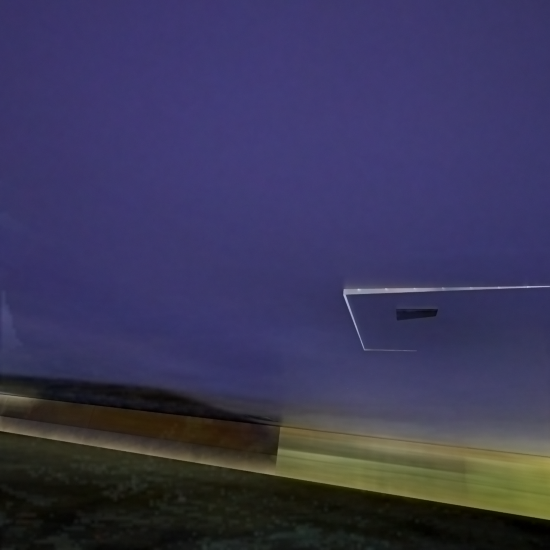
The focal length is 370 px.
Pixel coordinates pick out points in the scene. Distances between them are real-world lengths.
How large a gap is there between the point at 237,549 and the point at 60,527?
0.141 metres

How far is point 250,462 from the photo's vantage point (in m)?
1.385

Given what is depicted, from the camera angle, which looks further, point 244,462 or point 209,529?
point 244,462

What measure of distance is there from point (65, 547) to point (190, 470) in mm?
874

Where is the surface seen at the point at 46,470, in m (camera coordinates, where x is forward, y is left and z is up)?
(0.608, 0.378, -0.324)

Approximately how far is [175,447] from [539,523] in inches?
47.97

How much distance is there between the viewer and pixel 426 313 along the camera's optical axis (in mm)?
232

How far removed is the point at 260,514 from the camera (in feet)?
1.568

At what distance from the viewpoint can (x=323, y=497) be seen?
79.7 centimetres

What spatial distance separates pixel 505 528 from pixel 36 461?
0.918 meters

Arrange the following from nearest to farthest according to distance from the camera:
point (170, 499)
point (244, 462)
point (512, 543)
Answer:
point (170, 499)
point (512, 543)
point (244, 462)

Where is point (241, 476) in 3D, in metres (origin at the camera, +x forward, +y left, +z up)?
(1.076, 0.099, -0.590)

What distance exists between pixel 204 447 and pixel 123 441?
1.275ft

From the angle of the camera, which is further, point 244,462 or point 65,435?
point 65,435

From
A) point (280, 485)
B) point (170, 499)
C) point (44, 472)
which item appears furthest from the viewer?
point (280, 485)

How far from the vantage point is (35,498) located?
386 mm

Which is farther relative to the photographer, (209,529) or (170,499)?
(170,499)

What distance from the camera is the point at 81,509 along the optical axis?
0.364 metres

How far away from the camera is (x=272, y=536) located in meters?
0.363

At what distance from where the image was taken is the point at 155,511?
1.325ft

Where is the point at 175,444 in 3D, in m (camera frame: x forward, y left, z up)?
(1.504, 0.409, -0.693)

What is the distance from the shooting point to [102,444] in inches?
63.07

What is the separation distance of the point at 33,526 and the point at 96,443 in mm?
1556
